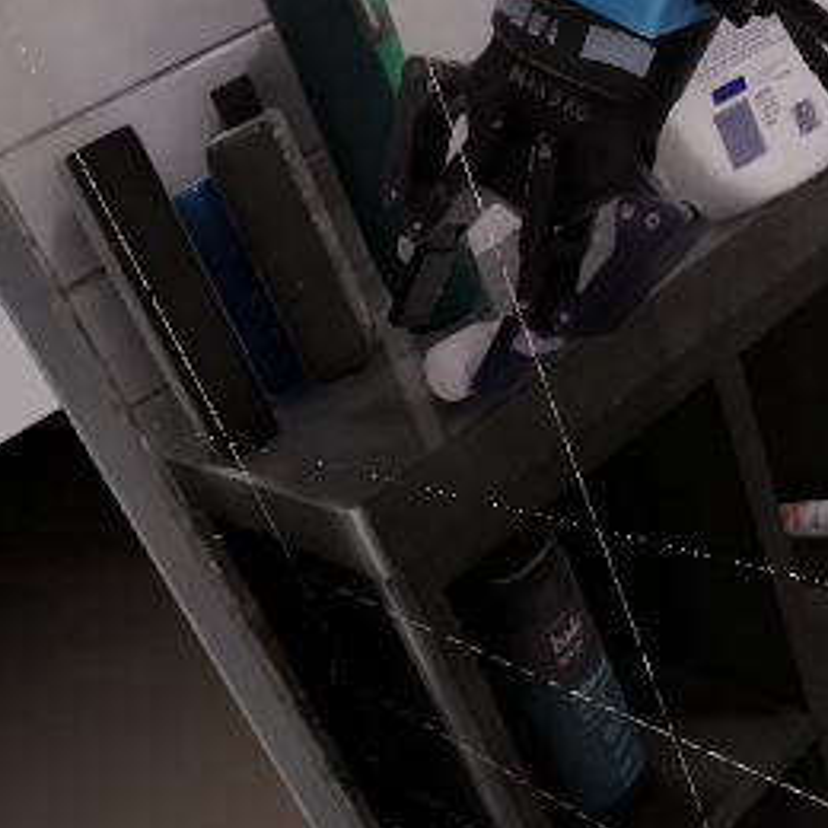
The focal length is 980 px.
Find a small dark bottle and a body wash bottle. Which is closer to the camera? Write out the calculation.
Small dark bottle: pixel (288, 195), depth ≈ 49.9 cm
Body wash bottle: pixel (593, 765), depth ≈ 55.9 cm
Depths: 49.9 < 55.9
Closer: small dark bottle
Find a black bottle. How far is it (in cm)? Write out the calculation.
Pixel: (144, 237)
Edge pixels: (91, 140), (229, 416)
Span in pixels = √((229 - 91)² + (416 - 140)²) = 309 px
Physical span ≈ 14.3 cm
Distance from the camera = focal length × physical span / span in pixels = 980 × 14.3 / 309 = 45.4 cm
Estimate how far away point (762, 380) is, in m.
0.736
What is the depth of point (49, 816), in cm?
215.0
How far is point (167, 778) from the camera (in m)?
2.079
